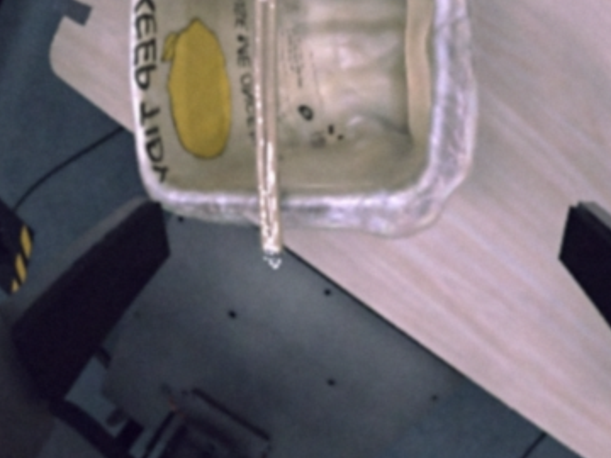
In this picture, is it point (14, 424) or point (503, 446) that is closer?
point (14, 424)

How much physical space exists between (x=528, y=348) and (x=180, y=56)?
1.216 ft

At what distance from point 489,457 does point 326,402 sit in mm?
758

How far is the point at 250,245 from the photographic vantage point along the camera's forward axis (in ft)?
1.977

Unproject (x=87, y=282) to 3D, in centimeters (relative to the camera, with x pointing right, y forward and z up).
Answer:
(-3.3, 6.0, -0.7)

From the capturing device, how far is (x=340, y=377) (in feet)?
2.087

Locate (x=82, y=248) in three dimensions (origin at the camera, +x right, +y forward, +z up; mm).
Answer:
(-37, 65, -2)

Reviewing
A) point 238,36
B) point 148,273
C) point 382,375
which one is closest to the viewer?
point 148,273

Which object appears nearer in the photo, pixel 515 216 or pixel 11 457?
pixel 11 457

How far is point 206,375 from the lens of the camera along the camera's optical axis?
27.71 inches

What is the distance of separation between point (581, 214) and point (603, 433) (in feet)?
1.500

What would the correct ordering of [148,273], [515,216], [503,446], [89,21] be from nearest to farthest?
[148,273], [515,216], [89,21], [503,446]

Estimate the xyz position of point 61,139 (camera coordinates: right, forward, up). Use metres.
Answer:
(-0.696, 1.086, 0.267)

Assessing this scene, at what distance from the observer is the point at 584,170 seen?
0.293 metres

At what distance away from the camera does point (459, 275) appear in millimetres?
348

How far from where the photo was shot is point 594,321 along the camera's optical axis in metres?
0.325

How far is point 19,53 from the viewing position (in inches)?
41.03

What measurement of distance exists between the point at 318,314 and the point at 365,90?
0.374 meters

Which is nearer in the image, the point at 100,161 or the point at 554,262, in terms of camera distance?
the point at 554,262

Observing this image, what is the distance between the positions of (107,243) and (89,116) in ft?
3.814

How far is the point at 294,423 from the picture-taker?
691 mm

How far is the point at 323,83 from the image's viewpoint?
0.318 m

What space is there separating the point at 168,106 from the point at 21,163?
1237mm
